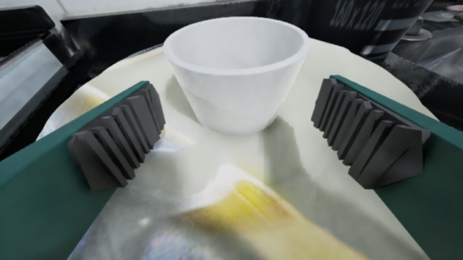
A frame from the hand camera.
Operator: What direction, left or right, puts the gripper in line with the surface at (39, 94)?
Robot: Left
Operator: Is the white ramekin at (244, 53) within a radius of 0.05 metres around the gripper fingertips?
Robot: No
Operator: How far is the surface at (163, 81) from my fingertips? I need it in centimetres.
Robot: About 10.0 centimetres
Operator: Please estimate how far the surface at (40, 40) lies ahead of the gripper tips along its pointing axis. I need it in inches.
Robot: About 6.9 inches
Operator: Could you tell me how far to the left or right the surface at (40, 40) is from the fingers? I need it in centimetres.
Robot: 28.0 centimetres left
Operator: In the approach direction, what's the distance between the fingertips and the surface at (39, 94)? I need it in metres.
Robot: About 0.103 metres
